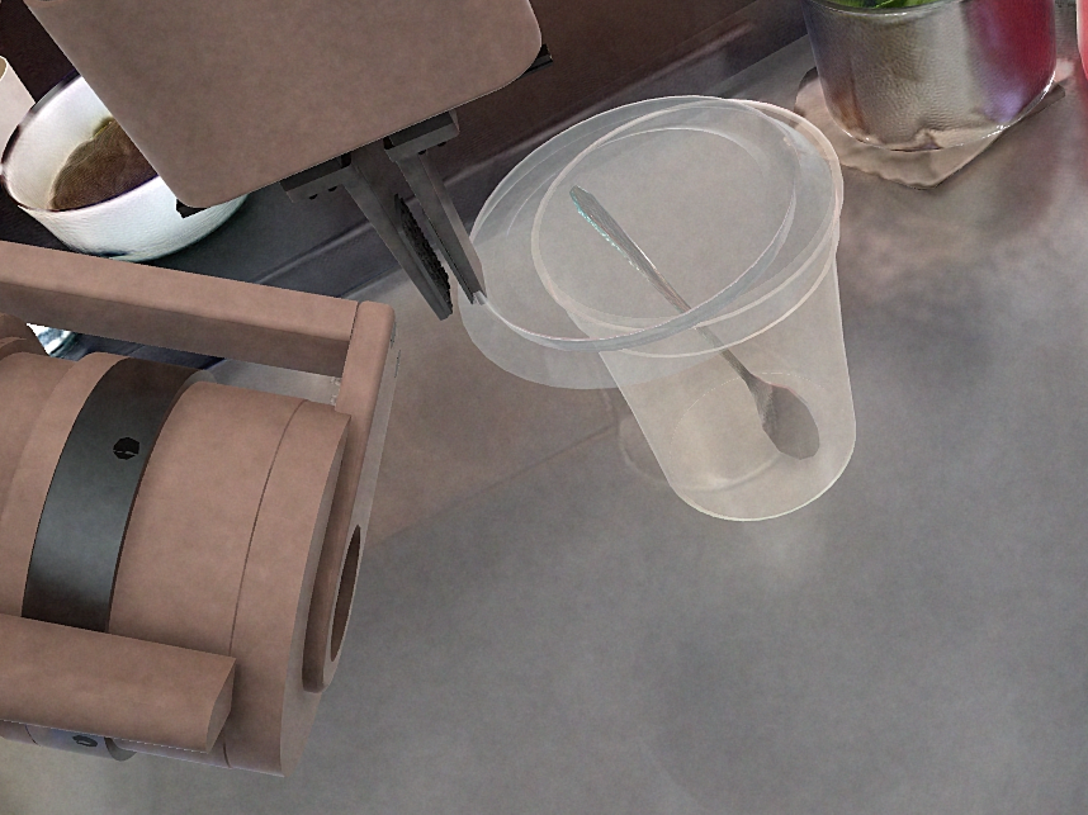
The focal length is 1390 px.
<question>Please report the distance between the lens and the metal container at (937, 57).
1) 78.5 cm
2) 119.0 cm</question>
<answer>1</answer>
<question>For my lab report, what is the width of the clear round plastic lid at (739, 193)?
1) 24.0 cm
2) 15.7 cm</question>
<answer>2</answer>
